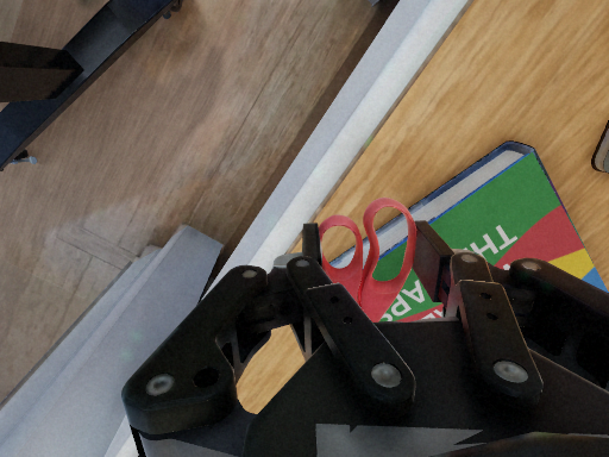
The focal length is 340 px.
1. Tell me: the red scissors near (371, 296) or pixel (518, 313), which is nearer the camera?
pixel (518, 313)
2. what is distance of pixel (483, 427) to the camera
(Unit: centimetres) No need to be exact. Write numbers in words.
seven centimetres
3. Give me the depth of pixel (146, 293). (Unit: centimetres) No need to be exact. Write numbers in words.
seventy centimetres
